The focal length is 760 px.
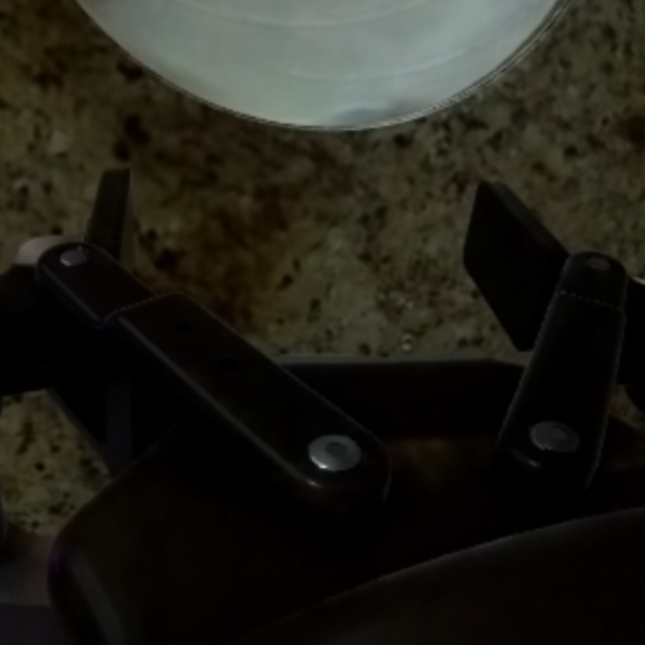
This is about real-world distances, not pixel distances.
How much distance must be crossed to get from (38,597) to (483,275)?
120 mm

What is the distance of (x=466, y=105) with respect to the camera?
1.170 ft

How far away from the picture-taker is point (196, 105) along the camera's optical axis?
1.066ft

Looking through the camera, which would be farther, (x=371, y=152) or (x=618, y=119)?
(x=618, y=119)

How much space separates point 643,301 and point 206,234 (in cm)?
23.9

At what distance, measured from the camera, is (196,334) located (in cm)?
9.2

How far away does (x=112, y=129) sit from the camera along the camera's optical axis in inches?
12.52

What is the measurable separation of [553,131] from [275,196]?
0.150m

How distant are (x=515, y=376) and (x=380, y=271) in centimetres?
26.2

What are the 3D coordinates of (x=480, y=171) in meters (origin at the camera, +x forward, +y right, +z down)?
(0.366, 0.079, -0.073)

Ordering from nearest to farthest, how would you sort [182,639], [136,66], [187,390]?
[182,639] → [187,390] → [136,66]

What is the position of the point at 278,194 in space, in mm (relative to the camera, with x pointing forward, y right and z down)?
(343, -20, -59)

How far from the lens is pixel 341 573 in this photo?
0.238ft

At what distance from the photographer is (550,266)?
137 millimetres

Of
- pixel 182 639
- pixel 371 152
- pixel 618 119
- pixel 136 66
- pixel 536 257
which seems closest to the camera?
pixel 182 639

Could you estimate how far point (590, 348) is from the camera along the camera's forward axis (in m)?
0.099

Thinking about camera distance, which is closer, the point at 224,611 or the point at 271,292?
the point at 224,611

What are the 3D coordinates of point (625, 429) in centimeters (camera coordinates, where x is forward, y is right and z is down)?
(9.5, 4.0, 1.5)

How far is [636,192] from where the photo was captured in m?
0.393

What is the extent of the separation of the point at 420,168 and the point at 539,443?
0.290m

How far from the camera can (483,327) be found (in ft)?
1.261

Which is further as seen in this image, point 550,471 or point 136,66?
point 136,66

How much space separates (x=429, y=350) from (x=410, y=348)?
10mm
